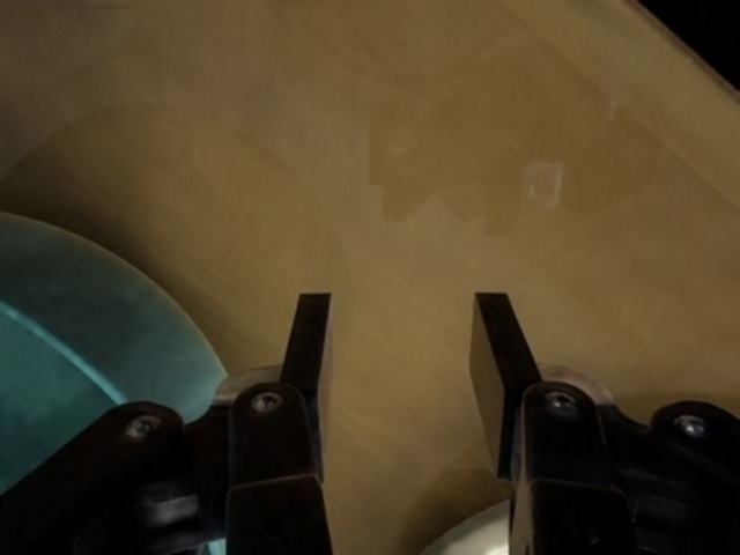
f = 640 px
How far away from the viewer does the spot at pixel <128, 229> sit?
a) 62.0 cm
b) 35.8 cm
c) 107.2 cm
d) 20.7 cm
d
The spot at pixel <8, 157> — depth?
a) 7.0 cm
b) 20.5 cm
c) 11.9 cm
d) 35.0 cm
b
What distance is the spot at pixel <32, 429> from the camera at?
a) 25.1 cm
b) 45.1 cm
a
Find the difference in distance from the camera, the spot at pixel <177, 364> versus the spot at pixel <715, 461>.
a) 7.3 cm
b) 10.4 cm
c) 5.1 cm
a
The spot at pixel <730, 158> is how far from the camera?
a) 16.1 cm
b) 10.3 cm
a
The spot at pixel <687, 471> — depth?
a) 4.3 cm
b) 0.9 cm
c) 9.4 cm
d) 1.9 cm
c
